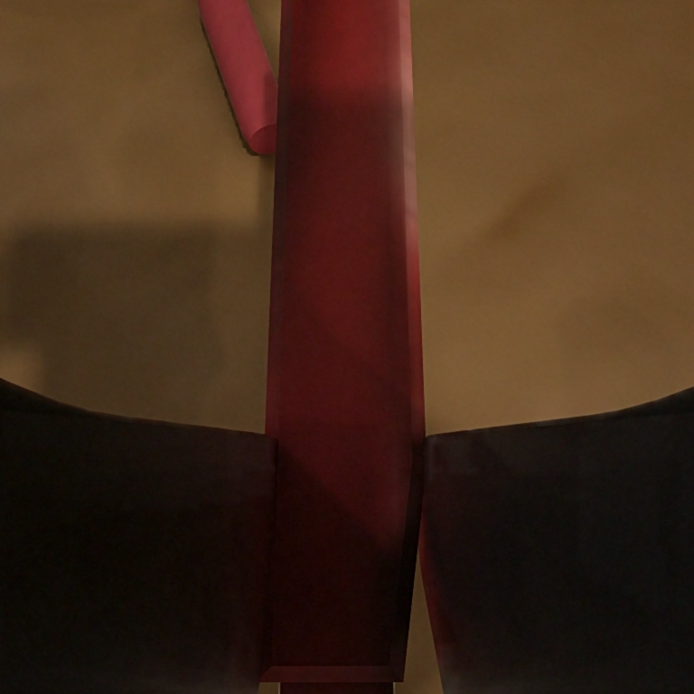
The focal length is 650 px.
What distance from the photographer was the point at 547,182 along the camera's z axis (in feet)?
0.612

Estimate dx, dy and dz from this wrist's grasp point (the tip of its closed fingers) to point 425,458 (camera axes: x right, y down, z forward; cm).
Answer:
(1.0, -0.3, -1.2)

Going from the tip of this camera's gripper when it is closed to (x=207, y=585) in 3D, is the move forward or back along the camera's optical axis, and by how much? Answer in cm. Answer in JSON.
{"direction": "back", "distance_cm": 4.5}

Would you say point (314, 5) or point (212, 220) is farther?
point (212, 220)

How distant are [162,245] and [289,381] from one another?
0.381 ft

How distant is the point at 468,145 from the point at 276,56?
0.068 metres

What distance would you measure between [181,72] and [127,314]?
0.268ft

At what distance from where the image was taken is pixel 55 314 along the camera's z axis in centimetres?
18.0

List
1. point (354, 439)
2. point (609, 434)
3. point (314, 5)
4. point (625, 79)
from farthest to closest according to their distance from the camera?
point (625, 79) → point (314, 5) → point (354, 439) → point (609, 434)

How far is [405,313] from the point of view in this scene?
86 mm

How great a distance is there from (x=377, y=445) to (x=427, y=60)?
15.9 centimetres

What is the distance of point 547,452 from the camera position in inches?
1.44

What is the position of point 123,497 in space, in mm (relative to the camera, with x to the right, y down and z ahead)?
(-11, 7, 31)

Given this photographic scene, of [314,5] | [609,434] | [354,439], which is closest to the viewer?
[609,434]

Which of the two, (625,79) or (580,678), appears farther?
(625,79)

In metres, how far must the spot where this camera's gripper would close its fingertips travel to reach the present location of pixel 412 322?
0.023

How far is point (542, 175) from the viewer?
18.7 cm

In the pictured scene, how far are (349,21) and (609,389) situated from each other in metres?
0.112

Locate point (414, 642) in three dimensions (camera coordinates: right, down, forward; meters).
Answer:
(0.016, 0.068, 0.150)

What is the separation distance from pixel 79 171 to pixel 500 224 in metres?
0.125

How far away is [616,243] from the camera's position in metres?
0.180

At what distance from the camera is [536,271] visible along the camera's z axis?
0.584 ft

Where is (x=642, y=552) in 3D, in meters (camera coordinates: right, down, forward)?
(0.012, 0.008, 0.026)

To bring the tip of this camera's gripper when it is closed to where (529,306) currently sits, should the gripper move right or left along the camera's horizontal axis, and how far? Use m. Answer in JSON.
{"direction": "right", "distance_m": 0.050}

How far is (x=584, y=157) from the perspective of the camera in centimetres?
18.9

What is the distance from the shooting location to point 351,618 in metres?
0.075
